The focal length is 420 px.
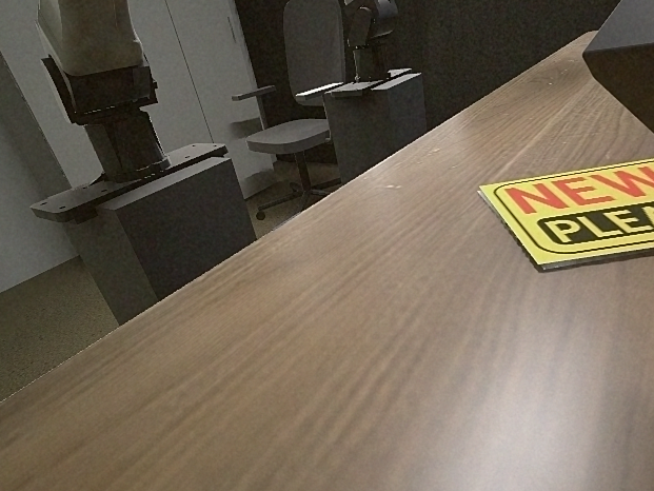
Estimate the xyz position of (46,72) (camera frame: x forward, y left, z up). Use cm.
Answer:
(39.4, 24.4, 15.3)

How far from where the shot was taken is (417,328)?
0.169 meters

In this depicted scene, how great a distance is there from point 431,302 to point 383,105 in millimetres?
625

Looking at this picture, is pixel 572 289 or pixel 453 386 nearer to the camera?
pixel 453 386

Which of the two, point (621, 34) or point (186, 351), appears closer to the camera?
point (621, 34)

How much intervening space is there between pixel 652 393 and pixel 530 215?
12.1 centimetres

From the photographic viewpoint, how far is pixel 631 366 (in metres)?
0.130

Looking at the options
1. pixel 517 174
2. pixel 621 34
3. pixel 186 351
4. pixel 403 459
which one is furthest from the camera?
pixel 517 174

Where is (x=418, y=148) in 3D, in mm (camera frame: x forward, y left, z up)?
(382, -86, 91)

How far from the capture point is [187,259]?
463 mm

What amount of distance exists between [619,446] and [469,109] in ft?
1.428

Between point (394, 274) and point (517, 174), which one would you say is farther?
point (517, 174)

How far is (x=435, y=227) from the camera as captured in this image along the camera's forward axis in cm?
24.1

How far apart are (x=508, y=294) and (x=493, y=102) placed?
38.2 cm

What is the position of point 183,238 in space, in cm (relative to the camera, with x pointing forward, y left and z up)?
(45.6, 14.8, 0.7)

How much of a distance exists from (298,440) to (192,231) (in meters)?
0.361

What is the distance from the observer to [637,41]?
3.50 inches

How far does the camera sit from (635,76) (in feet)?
0.311

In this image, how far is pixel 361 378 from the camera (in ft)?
0.498

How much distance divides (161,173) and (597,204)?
41.0cm

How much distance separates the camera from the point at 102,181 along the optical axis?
1.545 feet

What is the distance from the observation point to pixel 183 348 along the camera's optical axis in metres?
0.191

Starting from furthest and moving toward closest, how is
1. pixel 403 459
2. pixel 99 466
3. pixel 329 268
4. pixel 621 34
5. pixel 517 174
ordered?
1. pixel 517 174
2. pixel 329 268
3. pixel 99 466
4. pixel 403 459
5. pixel 621 34
